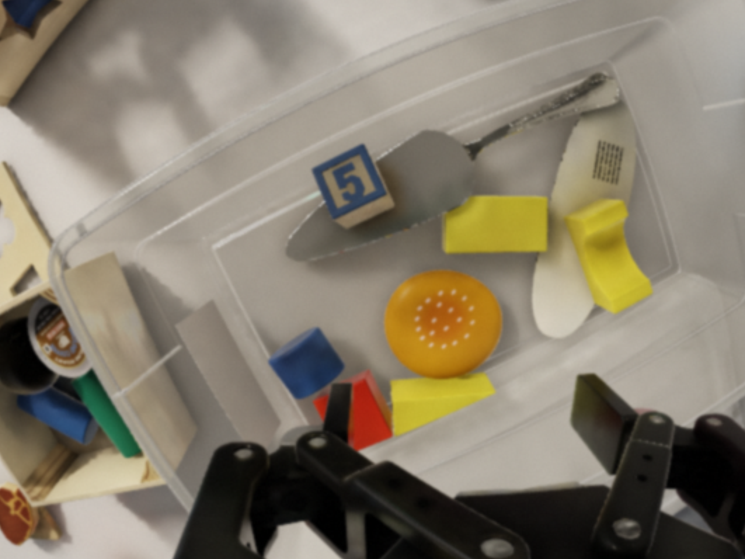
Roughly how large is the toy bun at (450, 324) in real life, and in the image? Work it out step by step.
Physical span ≈ 6.9 cm
Opposite edges: (384, 324), (501, 324)
Span in the image = 501 - 384 = 117 px
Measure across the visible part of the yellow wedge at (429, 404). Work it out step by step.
Physical span ≈ 5.0 cm
Opposite edges: (391, 408), (478, 401)
Span in the image = √((478 - 391)² + (408 - 401)²) = 87 px
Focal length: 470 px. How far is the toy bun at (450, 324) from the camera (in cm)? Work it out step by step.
Distance from the camera = focal length · physical span / span in the image = 470 · 6.9 / 117 = 27.7 cm
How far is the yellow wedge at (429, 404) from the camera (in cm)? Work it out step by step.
Distance from the camera = focal length · physical span / span in the image = 470 · 5.0 / 87 = 27.0 cm
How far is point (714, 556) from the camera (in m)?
0.066
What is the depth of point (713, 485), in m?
0.114
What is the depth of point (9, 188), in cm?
24.6
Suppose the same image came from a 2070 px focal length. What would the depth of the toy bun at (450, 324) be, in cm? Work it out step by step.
Distance from the camera = focal length · physical span / span in the image = 2070 · 6.9 / 117 = 122.1 cm
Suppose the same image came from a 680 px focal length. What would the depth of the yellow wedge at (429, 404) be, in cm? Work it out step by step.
Distance from the camera = focal length · physical span / span in the image = 680 · 5.0 / 87 = 39.1 cm
